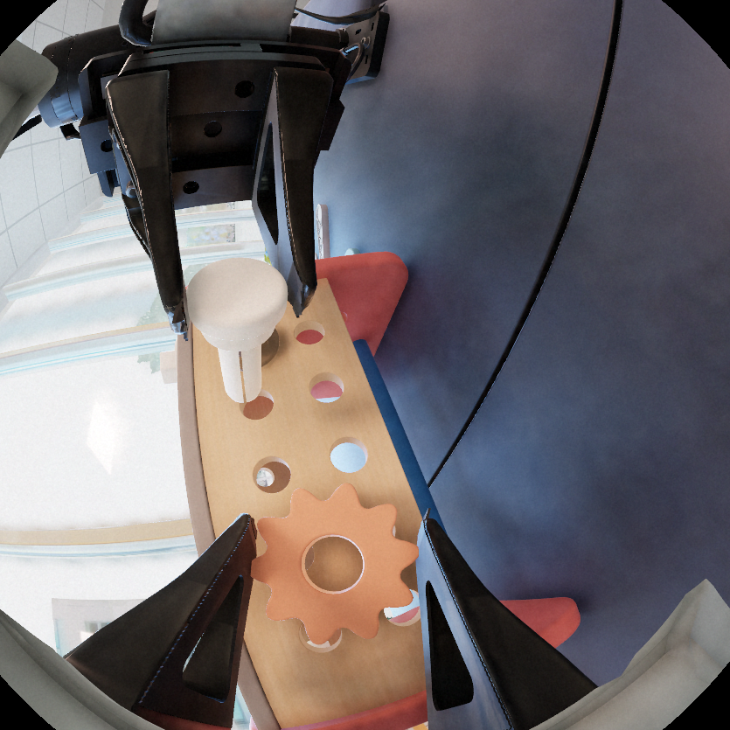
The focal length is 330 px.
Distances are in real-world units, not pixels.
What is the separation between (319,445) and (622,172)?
0.163 meters

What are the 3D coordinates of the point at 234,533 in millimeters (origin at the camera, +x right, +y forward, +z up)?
(-36, 78, -47)

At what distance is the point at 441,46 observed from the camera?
0.432 feet

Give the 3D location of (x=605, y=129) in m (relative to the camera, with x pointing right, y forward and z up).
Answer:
(0.089, 0.075, 0.087)

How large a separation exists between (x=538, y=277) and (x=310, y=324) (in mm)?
119

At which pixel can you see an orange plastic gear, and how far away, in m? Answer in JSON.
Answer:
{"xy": [324, 617], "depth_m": 0.077}

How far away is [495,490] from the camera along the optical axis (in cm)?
16.6

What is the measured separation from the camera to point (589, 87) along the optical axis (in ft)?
0.236

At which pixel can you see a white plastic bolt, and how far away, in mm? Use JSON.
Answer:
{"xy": [228, 300], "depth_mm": 71}

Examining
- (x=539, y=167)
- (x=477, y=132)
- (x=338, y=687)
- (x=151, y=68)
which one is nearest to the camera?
(x=151, y=68)

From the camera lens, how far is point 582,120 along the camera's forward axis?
8.2cm

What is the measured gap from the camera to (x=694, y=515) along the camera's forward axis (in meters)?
0.063

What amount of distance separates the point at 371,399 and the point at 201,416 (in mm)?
81

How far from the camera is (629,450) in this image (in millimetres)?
92

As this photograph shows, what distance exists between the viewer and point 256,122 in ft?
0.305

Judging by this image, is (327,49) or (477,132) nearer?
(327,49)

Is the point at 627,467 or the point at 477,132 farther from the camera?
the point at 477,132

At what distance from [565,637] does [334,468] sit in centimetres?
13.3

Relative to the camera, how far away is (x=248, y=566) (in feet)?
0.268
